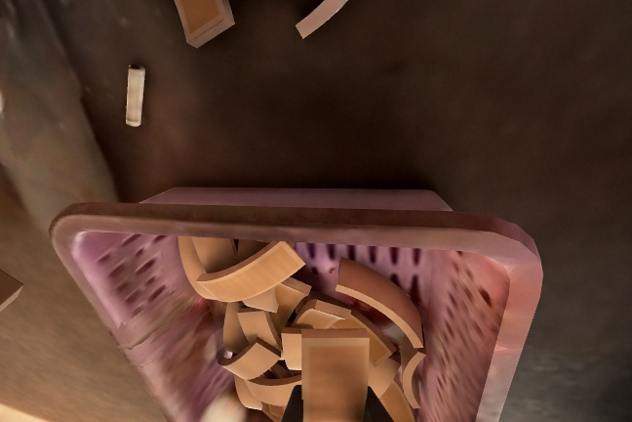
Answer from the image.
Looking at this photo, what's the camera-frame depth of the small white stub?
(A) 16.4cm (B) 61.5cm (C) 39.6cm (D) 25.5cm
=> A
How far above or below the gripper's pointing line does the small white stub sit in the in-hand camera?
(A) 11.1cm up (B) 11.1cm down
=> A
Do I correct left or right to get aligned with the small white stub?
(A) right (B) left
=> B
